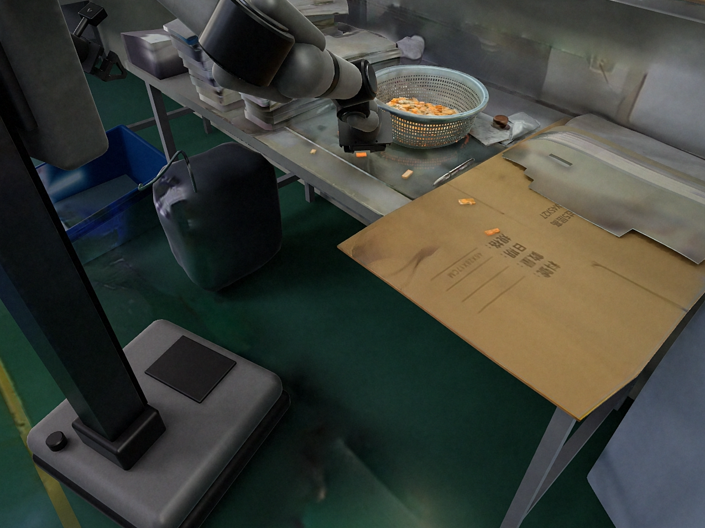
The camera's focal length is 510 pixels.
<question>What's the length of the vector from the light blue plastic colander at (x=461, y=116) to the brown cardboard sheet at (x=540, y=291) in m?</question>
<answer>0.42 metres</answer>
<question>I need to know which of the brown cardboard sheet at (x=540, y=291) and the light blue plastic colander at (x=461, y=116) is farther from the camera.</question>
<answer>the light blue plastic colander</answer>
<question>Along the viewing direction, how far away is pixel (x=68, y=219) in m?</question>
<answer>2.12 metres</answer>
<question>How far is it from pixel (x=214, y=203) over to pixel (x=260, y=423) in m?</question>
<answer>0.68 metres</answer>
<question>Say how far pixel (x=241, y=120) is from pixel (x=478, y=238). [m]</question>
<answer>0.66 metres</answer>
